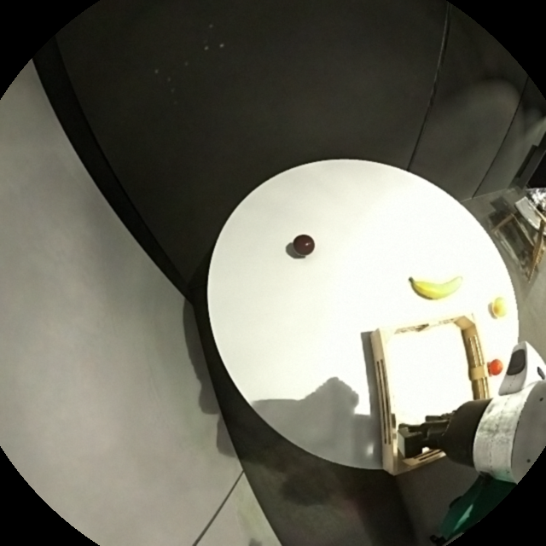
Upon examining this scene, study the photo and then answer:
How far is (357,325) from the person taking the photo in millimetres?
450

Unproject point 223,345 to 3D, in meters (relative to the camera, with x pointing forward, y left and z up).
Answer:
(0.446, 0.104, -0.152)

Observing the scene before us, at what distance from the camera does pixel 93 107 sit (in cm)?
38.0

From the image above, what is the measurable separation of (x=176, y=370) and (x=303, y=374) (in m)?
0.531

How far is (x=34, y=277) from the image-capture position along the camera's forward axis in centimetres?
22.0

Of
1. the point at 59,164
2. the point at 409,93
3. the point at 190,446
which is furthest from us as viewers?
the point at 409,93

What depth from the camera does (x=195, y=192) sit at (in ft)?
2.685

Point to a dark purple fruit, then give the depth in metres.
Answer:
[302, 248], 0.509 metres

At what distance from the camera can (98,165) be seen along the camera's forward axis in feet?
1.683

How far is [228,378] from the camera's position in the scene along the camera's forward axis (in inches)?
42.25

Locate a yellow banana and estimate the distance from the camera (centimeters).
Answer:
(445, 289), 43.6 centimeters

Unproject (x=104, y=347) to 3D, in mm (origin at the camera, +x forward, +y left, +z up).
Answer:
(373, 371, -164)

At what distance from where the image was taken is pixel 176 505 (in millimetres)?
278

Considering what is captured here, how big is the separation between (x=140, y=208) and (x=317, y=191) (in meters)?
0.689

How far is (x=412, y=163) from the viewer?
103.8 centimetres

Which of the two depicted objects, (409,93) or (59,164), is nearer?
(59,164)

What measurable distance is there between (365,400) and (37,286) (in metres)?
0.643

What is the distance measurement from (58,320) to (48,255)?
0.409ft

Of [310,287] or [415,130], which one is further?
[415,130]
